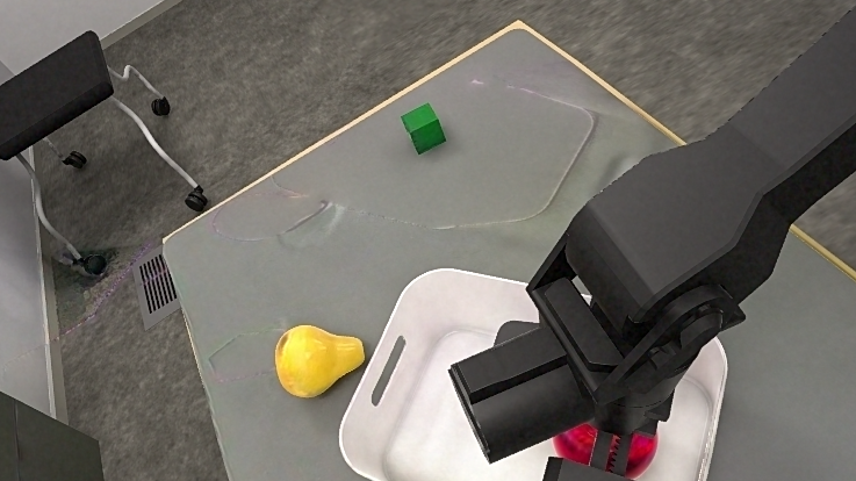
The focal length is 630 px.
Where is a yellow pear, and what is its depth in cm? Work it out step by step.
Location: (300, 375)
Edge pixels: (280, 380), (341, 335)
Span in the image = √((341 − 280)² + (380 − 335)²) = 76 px
Physical span ≈ 7.8 cm
Depth = focal length × physical span ÷ span in the image = 630 × 7.8 ÷ 76 = 64.7 cm
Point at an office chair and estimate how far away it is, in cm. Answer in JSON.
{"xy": [76, 100], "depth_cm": 194.5}
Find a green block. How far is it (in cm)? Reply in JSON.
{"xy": [417, 128], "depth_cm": 80.6}
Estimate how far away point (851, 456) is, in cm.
48.4
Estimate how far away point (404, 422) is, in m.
0.63
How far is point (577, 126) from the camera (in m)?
0.77
